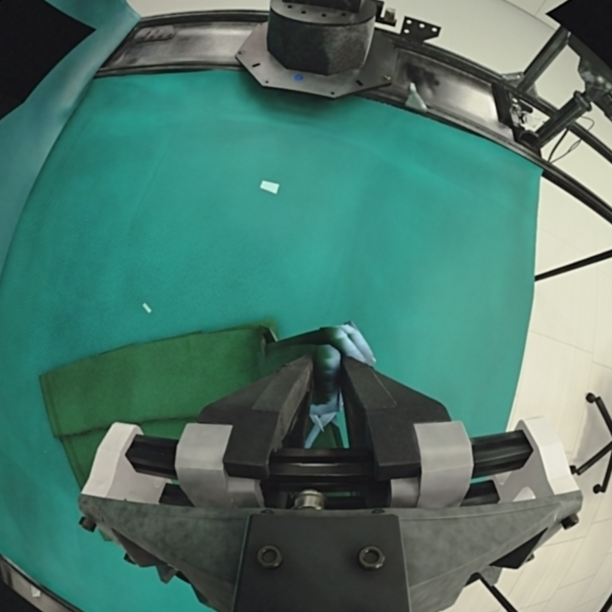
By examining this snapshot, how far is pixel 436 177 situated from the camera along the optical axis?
0.327 m

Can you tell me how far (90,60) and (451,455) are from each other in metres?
0.649

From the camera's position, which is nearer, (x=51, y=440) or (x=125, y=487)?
(x=125, y=487)

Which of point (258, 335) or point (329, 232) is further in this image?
point (329, 232)

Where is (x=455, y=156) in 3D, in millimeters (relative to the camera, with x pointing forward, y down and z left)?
(334, -195, -189)

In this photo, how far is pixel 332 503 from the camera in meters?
0.094

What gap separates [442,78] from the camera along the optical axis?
359 mm

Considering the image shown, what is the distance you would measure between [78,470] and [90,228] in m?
0.295

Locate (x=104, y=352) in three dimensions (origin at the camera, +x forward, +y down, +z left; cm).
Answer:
(28.9, 4.9, 22.3)

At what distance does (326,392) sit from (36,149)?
1.735 ft

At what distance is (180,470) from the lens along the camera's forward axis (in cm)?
6.9

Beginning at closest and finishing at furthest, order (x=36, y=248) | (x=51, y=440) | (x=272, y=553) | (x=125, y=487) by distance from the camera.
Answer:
(x=272, y=553) → (x=125, y=487) → (x=51, y=440) → (x=36, y=248)

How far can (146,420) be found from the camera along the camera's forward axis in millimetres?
276

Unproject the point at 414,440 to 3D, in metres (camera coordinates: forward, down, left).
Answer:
(0.071, 0.035, -0.028)

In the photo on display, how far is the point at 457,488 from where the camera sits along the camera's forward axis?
2.45 inches

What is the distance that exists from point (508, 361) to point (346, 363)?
0.900ft

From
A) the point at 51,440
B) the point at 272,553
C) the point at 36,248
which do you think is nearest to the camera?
the point at 272,553

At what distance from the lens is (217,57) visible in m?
0.355

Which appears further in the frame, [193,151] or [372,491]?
[193,151]

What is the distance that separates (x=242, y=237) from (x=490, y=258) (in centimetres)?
28.2

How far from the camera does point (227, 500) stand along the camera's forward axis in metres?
0.071

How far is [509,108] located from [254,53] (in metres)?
0.386

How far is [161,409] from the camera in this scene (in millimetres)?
277
